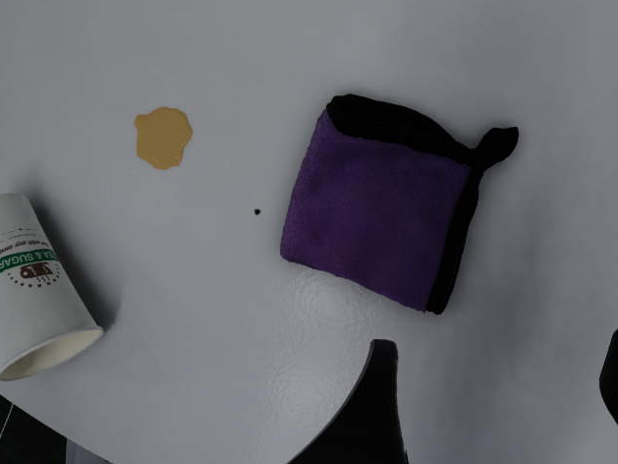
Which has the lower depth value, the spot at <1, 458> or the purple rag at pixel <384, 196>?
The purple rag at pixel <384, 196>.
Which has the lower depth value, the spot at <8, 3> or the white paper cup at pixel <36, 326>?
The white paper cup at pixel <36, 326>.
Which has the lower depth value, the spot at <20, 279> or the spot at <166, 60>?
The spot at <20, 279>.
i need the depth for the spot at <594, 116>
Answer in mm.
259 mm.
